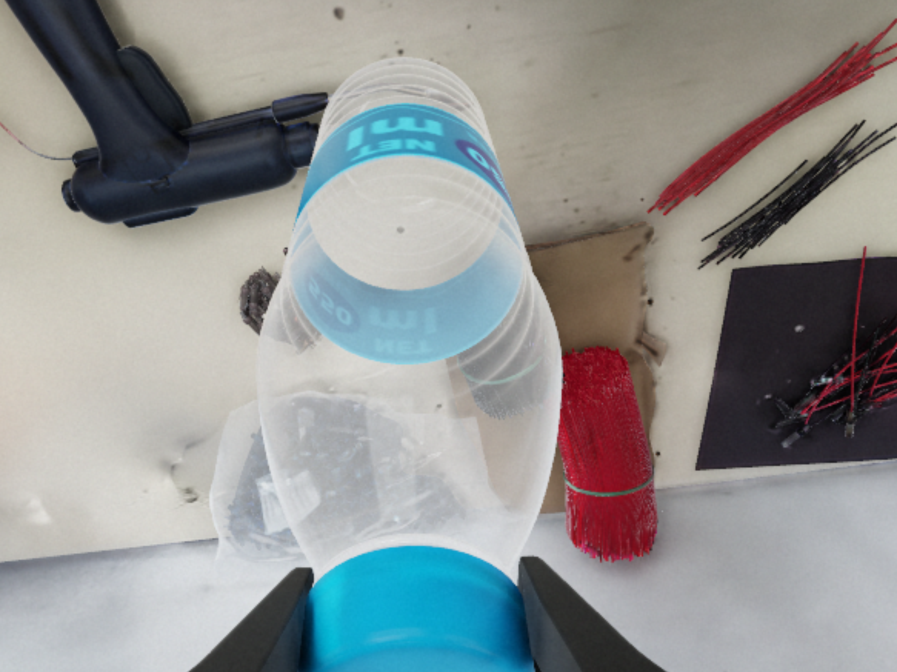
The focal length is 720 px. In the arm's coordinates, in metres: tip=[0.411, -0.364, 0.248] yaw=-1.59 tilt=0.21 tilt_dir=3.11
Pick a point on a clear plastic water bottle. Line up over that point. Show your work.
Clear plastic water bottle: at (416, 382)
Going straight down, the gripper lands at: (416, 145)
Gap right in the image: about 0.001 m
Gap up in the image: about 0.025 m (measured in the arm's xy plane; from this camera angle, the point appears below the landing spot)
Image right, in the arm's axes = (cos(yaw), sin(yaw)) = (cos(-1.59), sin(-1.59)) = (-0.019, -1.000)
Image up, in the arm's axes = (-sin(yaw), cos(yaw)) = (1.000, -0.019)
Move = gap right * image right + gap up * image up = 0.001 * (-0.019, -1.000) + 0.025 * (1.000, -0.019) = (0.025, -0.001) m
Goal = tip + move = (0.411, -0.364) + (0.025, -0.001) = (0.436, -0.365) m
Length of the move = sqrt(0.025^2 + (-0.001)^2) = 0.025 m
Lined up to begin with (within 0.02 m)? 0.025 >= 0.02, so no
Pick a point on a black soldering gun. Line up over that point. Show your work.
Black soldering gun: at (130, 119)
Going straight down, the gripper lands at: (416, 145)
Gap right in the image: about -0.126 m
Gap up in the image: about -0.004 m
Image right, in the arm's axes = (cos(yaw), sin(yaw)) = (cos(-1.59), sin(-1.59)) = (-0.019, -1.000)
Image up, in the arm's axes = (-sin(yaw), cos(yaw)) = (1.000, -0.019)
Move = gap right * image right + gap up * image up = -0.126 * (-0.019, -1.000) + (-0.004) * (1.000, -0.019) = (-0.002, 0.126) m
Goal = tip + move = (0.411, -0.364) + (-0.002, 0.126) = (0.409, -0.238) m
Length of the move = sqrt((-0.002)^2 + 0.126^2) = 0.126 m
Lined up to begin with (within 0.02 m)? 0.126 >= 0.02, so no
